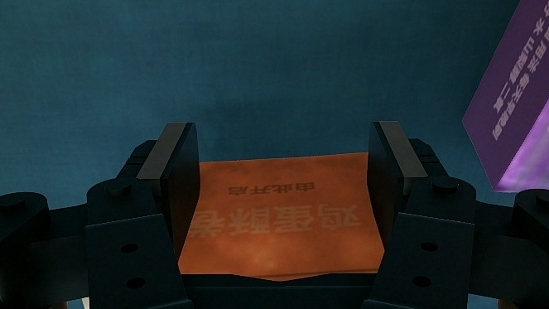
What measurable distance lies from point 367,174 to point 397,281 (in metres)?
0.085

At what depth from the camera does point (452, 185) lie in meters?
0.111

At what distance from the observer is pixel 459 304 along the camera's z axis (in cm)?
7.3

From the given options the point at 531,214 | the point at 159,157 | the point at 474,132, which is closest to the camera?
the point at 531,214

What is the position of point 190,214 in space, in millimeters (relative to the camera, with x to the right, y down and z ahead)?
(-21, 15, 147)

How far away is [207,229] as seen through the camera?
150mm

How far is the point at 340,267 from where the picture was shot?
0.446ft

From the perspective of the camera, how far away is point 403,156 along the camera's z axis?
0.426 feet

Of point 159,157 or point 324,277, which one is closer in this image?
point 324,277

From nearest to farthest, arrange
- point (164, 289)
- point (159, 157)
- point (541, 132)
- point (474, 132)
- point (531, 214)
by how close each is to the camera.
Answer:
point (164, 289), point (531, 214), point (159, 157), point (541, 132), point (474, 132)

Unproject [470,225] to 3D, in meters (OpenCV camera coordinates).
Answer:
(0.031, 0.011, 0.090)

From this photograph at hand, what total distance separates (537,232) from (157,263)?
0.065 m

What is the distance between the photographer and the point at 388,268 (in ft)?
0.263

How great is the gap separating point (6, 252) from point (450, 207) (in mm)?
78

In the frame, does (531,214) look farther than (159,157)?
No

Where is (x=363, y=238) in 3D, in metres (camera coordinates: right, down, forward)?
(0.022, 0.021, 0.143)

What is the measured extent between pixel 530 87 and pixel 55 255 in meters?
0.144

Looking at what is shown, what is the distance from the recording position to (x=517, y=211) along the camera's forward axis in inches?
4.20

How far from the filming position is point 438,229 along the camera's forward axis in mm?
89

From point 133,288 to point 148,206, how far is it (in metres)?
0.030

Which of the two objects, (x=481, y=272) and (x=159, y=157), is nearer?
(x=481, y=272)

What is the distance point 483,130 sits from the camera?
20.3cm
